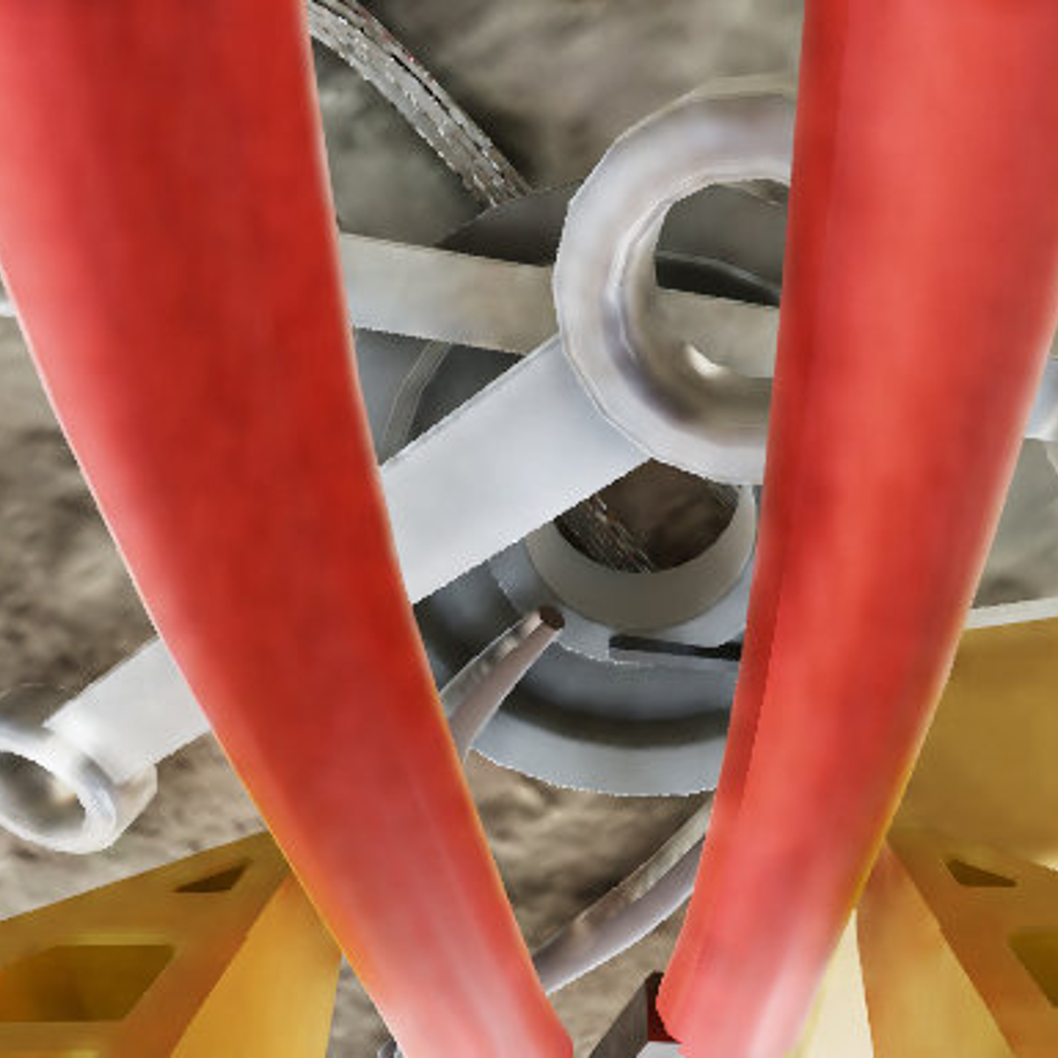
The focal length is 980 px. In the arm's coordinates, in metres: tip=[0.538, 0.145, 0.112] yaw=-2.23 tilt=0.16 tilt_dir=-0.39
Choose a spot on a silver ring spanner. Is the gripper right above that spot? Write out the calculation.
Silver ring spanner: at (615, 420)
Going straight down, the gripper lands at: (634, 464)
Gap right in the picture ≈ 0.000 m
Gap up in the picture ≈ 0.030 m
Picture right, in the arm's axes = (cos(yaw), sin(yaw)) = (cos(-2.23), sin(-2.23)) = (-0.612, -0.790)
Picture up, in the arm's axes = (-sin(yaw), cos(yaw)) = (0.790, -0.612)
Move = gap right * picture right + gap up * picture up = 0.000 * (-0.612, -0.790) + 0.030 * (0.790, -0.612) = (0.024, -0.018) m
Goal = tip + move = (0.538, 0.145) + (0.024, -0.018) = (0.562, 0.127) m
Length of the move = sqrt(0.024^2 + (-0.018)^2) = 0.030 m
Lined up (within 0.02 m)? 0.030 >= 0.02, so no
